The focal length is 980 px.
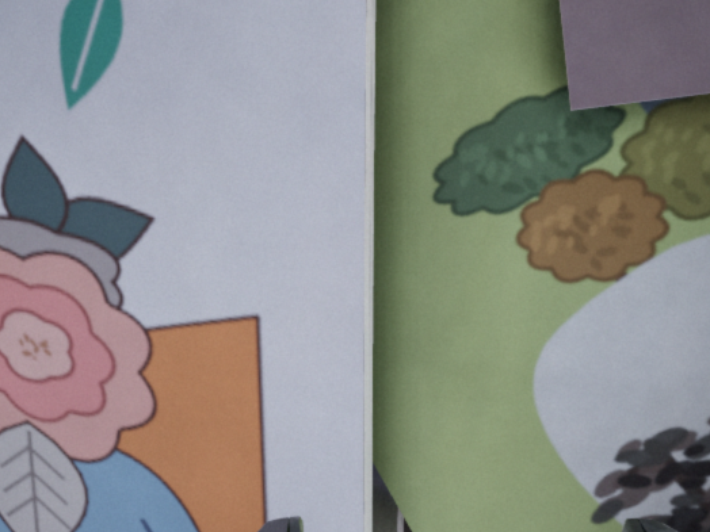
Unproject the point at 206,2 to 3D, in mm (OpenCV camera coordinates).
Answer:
(-19, -34, 127)

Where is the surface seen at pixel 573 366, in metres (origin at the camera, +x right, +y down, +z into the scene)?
(0.032, 0.015, 0.144)

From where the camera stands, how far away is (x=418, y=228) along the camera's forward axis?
0.145 m

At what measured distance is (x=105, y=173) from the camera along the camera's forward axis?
0.465 ft

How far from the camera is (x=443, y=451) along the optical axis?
0.499 feet

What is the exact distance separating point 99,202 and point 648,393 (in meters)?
0.084

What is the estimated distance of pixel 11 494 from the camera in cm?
17.0

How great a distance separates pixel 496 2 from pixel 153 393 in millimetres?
78

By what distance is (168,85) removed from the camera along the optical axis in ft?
0.438

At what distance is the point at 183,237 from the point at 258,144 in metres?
0.019

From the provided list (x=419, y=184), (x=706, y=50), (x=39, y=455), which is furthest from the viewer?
(x=39, y=455)

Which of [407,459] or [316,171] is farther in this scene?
[407,459]

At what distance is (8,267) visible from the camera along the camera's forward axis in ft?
0.503

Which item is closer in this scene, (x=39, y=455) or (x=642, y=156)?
(x=642, y=156)

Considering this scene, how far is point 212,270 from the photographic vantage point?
0.141 metres

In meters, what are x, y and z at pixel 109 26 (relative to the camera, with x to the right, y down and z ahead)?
(-0.034, -0.033, 0.133)

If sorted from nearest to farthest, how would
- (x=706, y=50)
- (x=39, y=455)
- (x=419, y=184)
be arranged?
(x=706, y=50)
(x=419, y=184)
(x=39, y=455)

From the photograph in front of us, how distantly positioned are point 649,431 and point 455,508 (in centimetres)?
3.2

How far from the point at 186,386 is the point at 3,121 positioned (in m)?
0.048

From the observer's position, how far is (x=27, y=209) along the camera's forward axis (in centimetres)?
14.8

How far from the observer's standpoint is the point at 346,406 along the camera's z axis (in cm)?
14.0

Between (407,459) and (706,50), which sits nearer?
(706,50)
